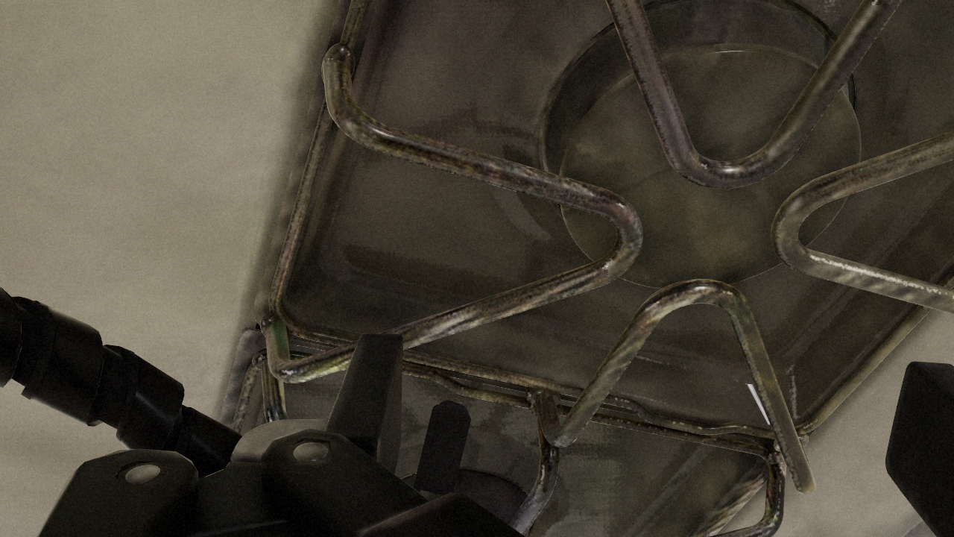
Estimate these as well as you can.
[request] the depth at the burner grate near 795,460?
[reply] 31.8 cm
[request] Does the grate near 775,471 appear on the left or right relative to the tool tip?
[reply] right
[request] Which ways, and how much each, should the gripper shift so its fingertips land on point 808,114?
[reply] 5.0 cm right / 3.6 cm up / 6.6 cm forward
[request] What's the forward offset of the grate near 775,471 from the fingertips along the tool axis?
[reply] 16.3 cm
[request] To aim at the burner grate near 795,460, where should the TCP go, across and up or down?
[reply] 8.0 cm right / 9.4 cm down
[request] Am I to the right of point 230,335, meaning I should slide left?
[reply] yes
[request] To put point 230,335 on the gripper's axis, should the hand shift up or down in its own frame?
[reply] down
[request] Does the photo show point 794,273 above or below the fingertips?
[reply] above
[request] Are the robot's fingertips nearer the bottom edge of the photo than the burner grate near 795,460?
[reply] no
